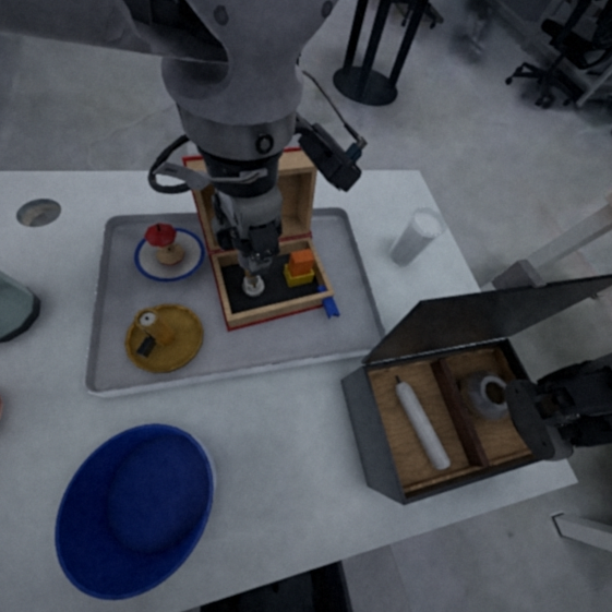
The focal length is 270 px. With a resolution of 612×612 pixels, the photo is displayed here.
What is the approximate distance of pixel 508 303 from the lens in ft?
0.70

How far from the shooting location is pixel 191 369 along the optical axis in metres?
0.34

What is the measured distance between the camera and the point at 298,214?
0.44 metres

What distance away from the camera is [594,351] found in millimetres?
1402

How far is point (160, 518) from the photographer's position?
276 millimetres

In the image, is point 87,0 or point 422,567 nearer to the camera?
point 87,0

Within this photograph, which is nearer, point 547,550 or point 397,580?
point 397,580

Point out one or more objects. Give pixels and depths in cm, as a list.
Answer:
- saucer (153, 265): 38.8 cm
- candlestick (147, 342): 31.0 cm
- candle (411, 400): 28.8 cm
- blue container (105, 530): 26.0 cm
- case (462, 323): 23.4 cm
- small grey bowl (472, 390): 30.4 cm

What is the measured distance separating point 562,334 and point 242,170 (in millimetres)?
1889

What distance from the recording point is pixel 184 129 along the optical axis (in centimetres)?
16.5

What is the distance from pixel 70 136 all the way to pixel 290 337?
78.67 inches

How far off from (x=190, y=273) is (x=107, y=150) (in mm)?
1689

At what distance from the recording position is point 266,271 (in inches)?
12.30

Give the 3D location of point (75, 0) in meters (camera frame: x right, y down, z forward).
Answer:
(-0.069, -0.092, 0.079)

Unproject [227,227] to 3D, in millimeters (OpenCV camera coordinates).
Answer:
(-86, -86, 289)

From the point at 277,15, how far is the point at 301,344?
32.5cm

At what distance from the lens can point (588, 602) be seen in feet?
3.08

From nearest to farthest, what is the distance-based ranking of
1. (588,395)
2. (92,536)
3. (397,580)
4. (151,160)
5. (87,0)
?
(87,0), (588,395), (92,536), (397,580), (151,160)
